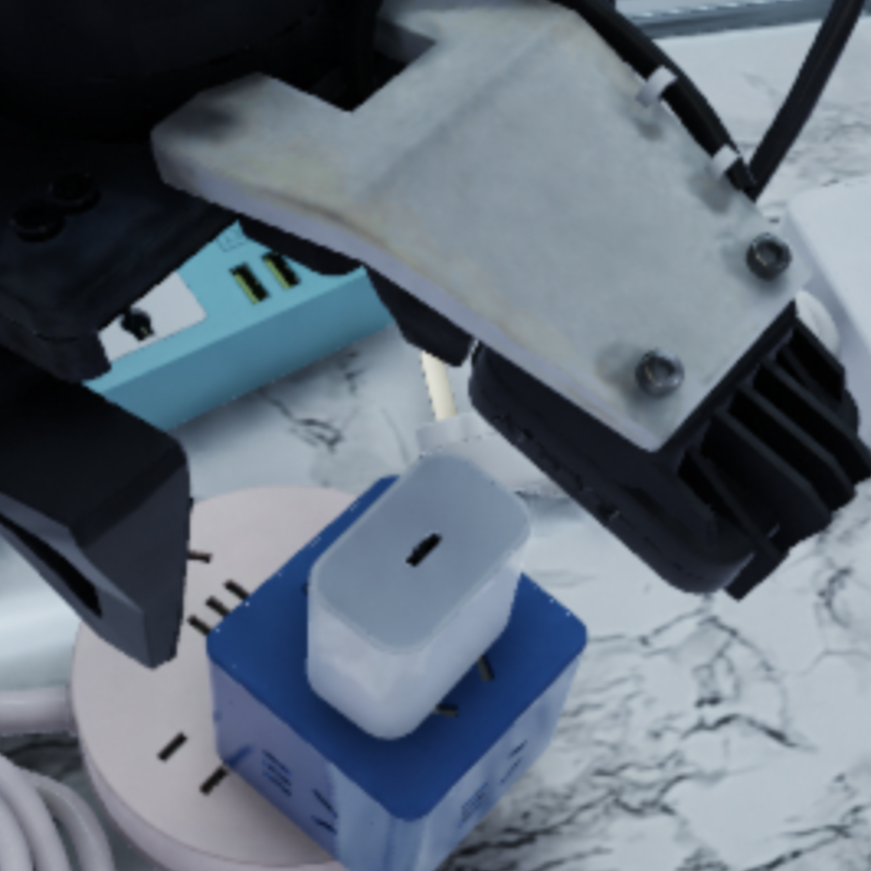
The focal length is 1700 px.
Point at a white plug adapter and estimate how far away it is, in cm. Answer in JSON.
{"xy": [368, 613], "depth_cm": 31.0}
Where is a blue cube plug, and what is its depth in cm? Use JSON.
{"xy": [289, 731], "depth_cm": 34.5}
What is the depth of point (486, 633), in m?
0.346
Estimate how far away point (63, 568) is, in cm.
27.7
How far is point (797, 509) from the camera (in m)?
0.218
